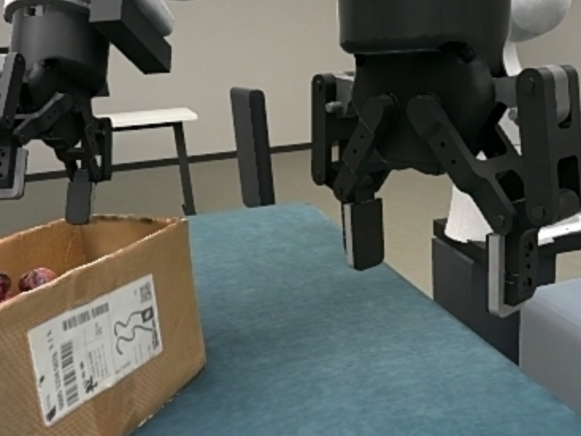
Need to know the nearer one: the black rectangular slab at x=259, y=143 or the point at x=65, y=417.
The point at x=65, y=417
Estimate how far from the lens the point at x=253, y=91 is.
About 191.5 cm
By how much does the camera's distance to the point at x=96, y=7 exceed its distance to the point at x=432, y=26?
About 25.4 cm
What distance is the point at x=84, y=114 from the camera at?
About 53.4 cm
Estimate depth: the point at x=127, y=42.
About 51.1 cm
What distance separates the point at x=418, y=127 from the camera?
About 25.5 cm
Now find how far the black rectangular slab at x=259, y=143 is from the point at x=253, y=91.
About 16.2 cm
